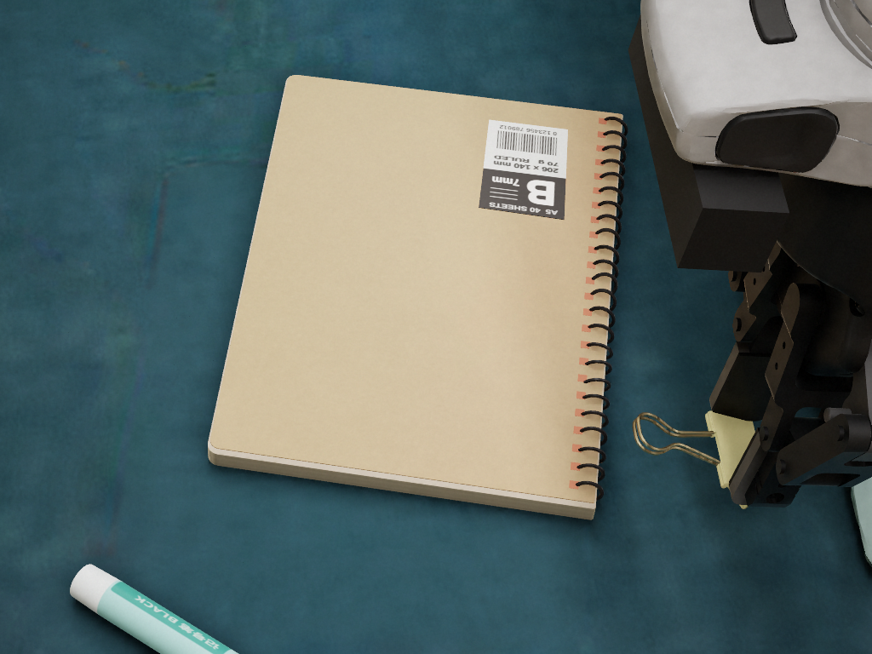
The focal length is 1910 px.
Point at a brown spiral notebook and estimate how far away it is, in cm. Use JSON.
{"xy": [496, 329], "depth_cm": 76.1}
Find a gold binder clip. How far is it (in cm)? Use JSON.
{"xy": [730, 449], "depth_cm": 69.0}
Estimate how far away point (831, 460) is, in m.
0.591
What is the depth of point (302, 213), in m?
0.794
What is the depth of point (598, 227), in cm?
79.9
